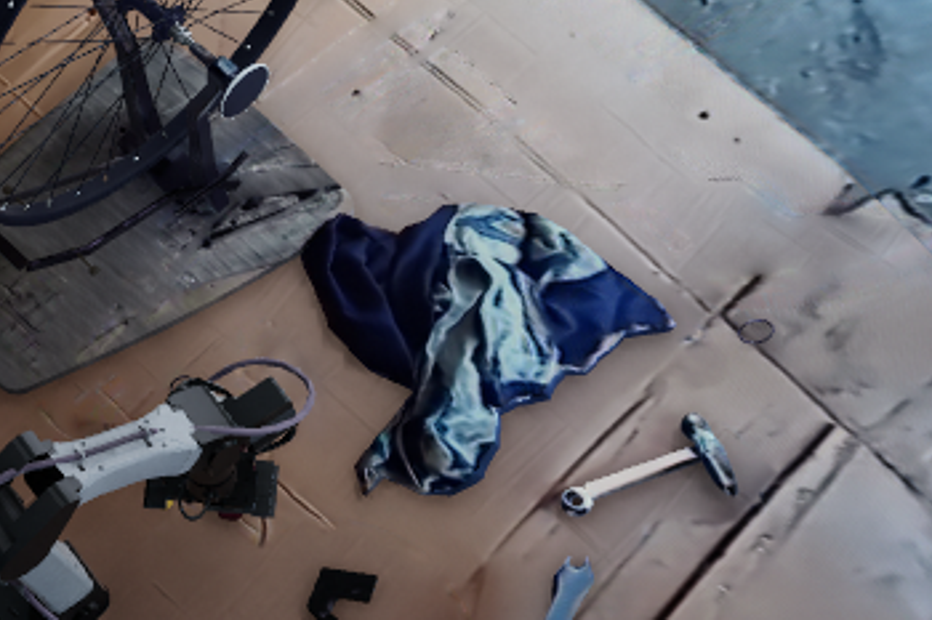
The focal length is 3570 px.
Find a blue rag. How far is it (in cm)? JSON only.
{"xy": [493, 317], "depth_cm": 403.3}
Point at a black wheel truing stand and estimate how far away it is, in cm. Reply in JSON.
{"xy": [174, 211], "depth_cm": 407.2}
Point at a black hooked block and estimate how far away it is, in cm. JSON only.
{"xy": [352, 586], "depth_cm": 394.0}
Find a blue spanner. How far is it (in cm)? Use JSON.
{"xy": [563, 592], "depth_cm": 393.3}
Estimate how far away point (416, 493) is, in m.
3.998
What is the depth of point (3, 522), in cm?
354.4
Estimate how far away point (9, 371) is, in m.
4.067
